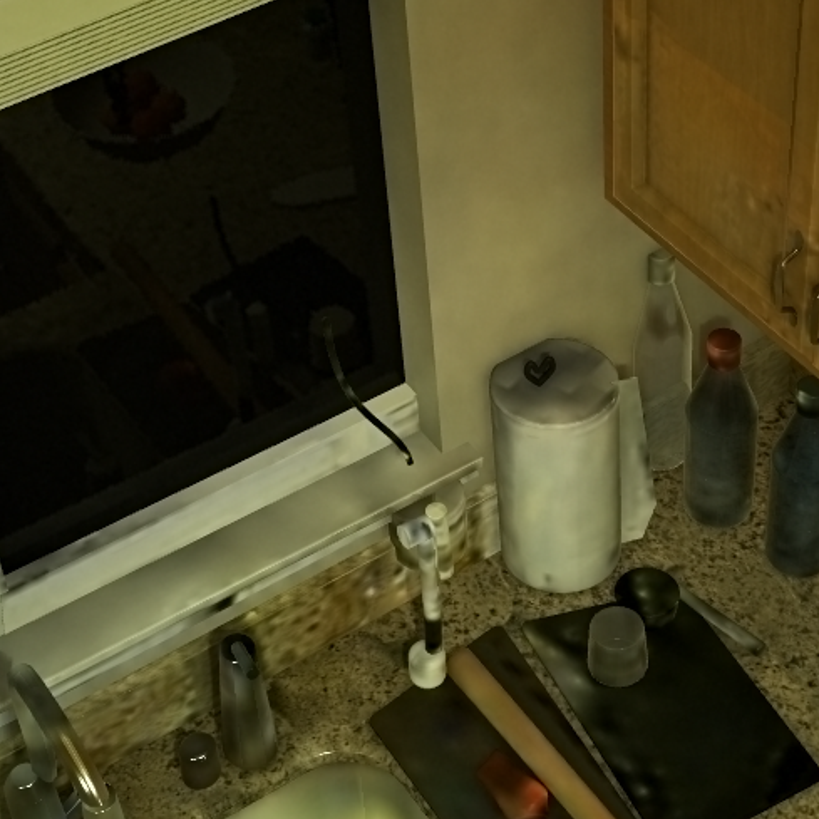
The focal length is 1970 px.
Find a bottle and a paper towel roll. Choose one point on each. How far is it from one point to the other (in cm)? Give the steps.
Bottle: at (729, 458), depth: about 240.2 cm
Paper towel roll: at (600, 461), depth: about 229.9 cm
Gap across the image: about 16.6 cm
Depth gap = 240.2 - 229.9 = 10.3 cm
Straight-line distance = sqrt(gap across the image^2 + depth gap^2) = sqrt(16.6^2 + 10.3^2) = 19.5 cm
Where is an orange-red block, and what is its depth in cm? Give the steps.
Pixel: (516, 806)
Opposite edges: (482, 764), (543, 818)
Size in pixels = sqrt((543 - 482)^2 + (818 - 764)^2) = 81 px
Real size: about 9.6 cm
Distance from the camera = focal length * real size / size in pixels = 1970 * 9.6 / 81 = 233.5 cm
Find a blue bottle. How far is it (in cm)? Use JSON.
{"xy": [814, 501], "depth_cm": 232.8}
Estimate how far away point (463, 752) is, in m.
2.26
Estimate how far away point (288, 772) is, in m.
2.27
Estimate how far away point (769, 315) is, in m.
2.02
